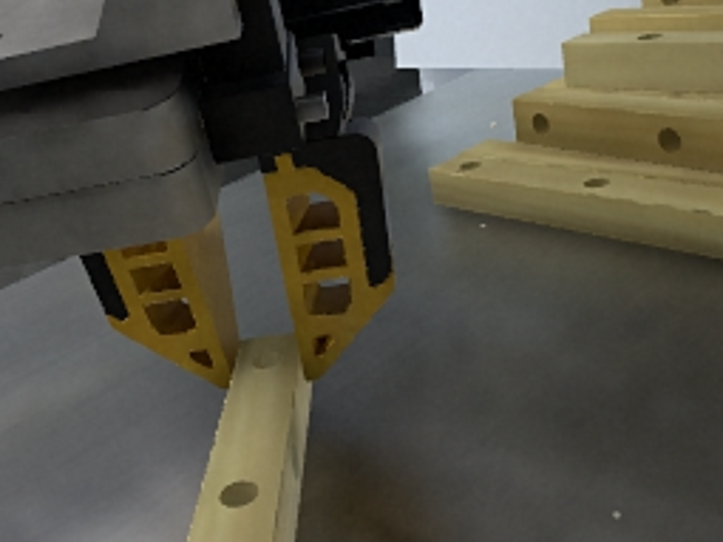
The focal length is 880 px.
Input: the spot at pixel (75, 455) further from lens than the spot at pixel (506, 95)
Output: no
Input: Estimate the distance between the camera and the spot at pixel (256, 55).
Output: The scene depth at the spot at pixel (256, 55) is 5.1 inches.
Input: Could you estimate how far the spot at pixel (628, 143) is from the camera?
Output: The spot at pixel (628, 143) appears at a camera distance of 12.8 inches.
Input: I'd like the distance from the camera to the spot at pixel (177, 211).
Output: The spot at pixel (177, 211) is at a depth of 5.1 inches.
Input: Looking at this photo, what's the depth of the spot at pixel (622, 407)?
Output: In this image, the depth of the spot at pixel (622, 407) is roughly 8.8 inches.
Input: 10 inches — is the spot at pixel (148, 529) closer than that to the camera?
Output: yes
